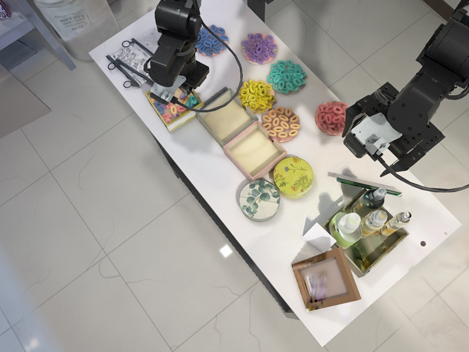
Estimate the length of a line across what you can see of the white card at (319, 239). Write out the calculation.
Physical size ≈ 6.3 cm
Endpoints: (309, 230), (329, 248)
Size in the image = √((329 − 309)² + (248 − 230)²) = 27 px
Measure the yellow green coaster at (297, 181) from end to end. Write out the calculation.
Physical size ≈ 10.1 cm
Endpoints: (272, 176), (313, 176)
Size in the image = 313 − 272 = 41 px
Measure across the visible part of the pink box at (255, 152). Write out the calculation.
Physical size ≈ 12.3 cm
Endpoints: (239, 133), (270, 170)
Size in the image = √((270 − 239)² + (170 − 133)²) = 48 px
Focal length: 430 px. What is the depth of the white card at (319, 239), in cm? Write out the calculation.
Distance = focal length × physical size ÷ size in the image = 430 × 6.3 ÷ 27 = 100.3 cm
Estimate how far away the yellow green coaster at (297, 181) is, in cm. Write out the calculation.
Distance = focal length × physical size ÷ size in the image = 430 × 10.1 ÷ 41 = 105.9 cm
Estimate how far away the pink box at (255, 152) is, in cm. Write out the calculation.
Distance = focal length × physical size ÷ size in the image = 430 × 12.3 ÷ 48 = 110.2 cm
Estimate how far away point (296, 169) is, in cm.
107.6
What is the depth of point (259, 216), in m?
1.04
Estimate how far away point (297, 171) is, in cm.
107.4
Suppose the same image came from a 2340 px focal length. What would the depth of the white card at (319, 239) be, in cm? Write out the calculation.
Distance = focal length × physical size ÷ size in the image = 2340 × 6.3 ÷ 27 = 546.0 cm
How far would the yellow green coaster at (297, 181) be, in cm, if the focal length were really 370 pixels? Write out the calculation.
Distance = focal length × physical size ÷ size in the image = 370 × 10.1 ÷ 41 = 91.1 cm
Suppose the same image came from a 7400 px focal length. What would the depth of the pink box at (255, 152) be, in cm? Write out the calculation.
Distance = focal length × physical size ÷ size in the image = 7400 × 12.3 ÷ 48 = 1896.2 cm
